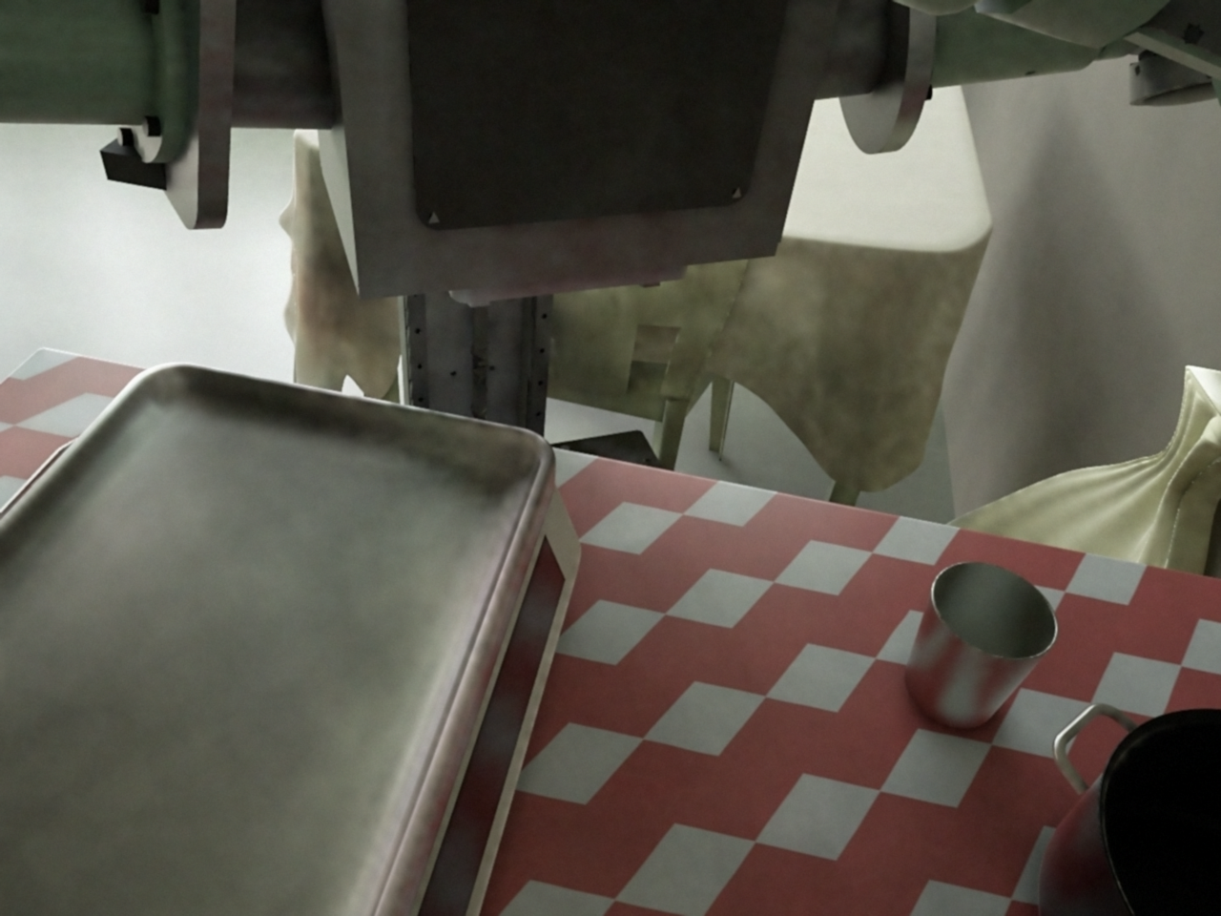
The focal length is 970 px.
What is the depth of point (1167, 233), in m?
1.140
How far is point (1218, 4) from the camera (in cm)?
16.7
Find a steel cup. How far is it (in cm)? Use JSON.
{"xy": [957, 633], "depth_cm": 58.2}
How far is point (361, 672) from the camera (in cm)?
42.5
